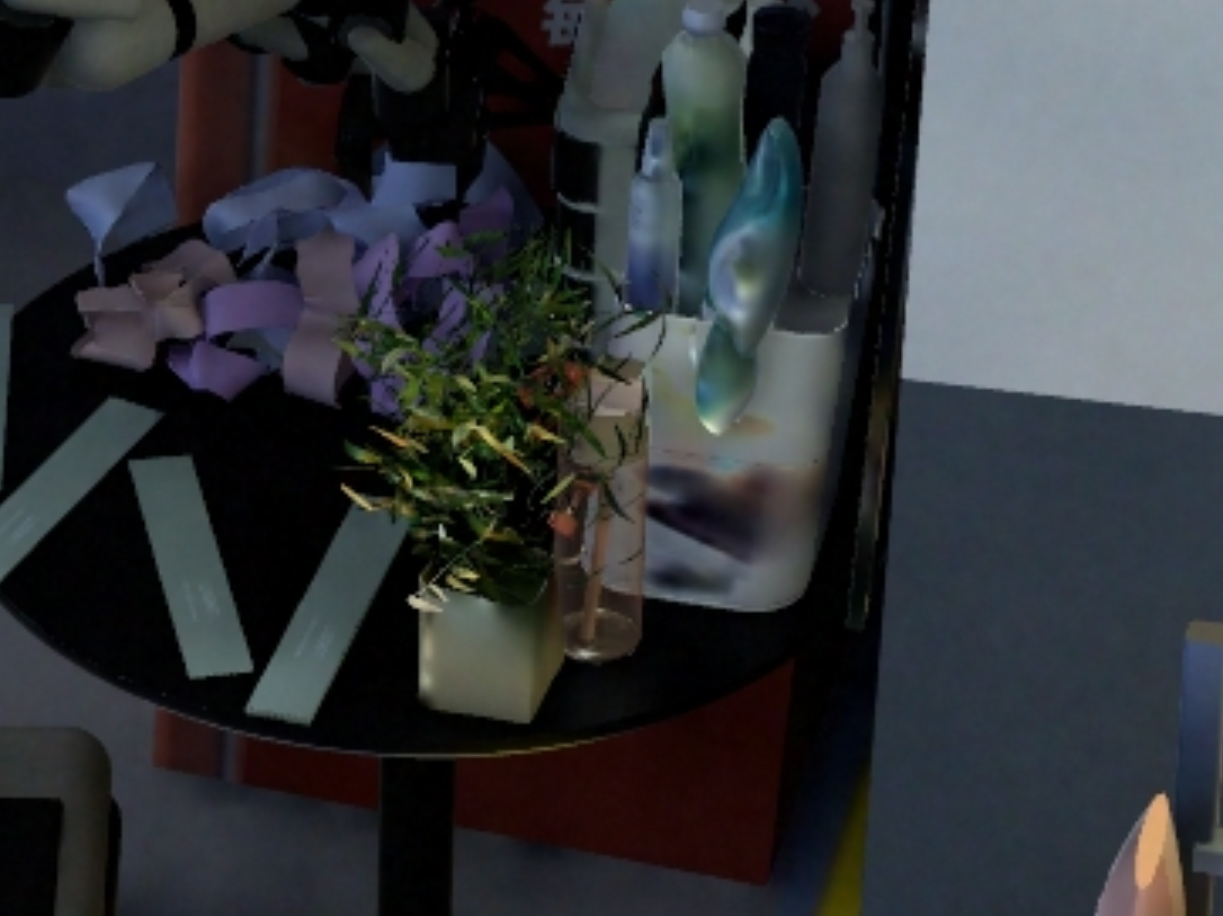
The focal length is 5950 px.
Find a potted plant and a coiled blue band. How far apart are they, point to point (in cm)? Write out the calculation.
Potted plant: pixel (508, 623), depth ≈ 447.9 cm
Coiled blue band: pixel (228, 218), depth ≈ 491.6 cm
Gap in the image plane ≈ 41.5 cm
Depth gap = 491.6 − 447.9 = 43.7 cm
Total distance = √(gap in the image plane² + depth gap²) = √(41.5² + 43.7²) = 60.3 cm
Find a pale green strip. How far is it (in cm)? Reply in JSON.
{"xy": [25, 525], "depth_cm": 469.3}
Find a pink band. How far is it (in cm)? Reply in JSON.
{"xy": [319, 356], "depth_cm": 483.2}
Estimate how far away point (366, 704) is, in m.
4.532
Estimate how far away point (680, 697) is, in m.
4.564
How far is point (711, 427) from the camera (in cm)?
450.3
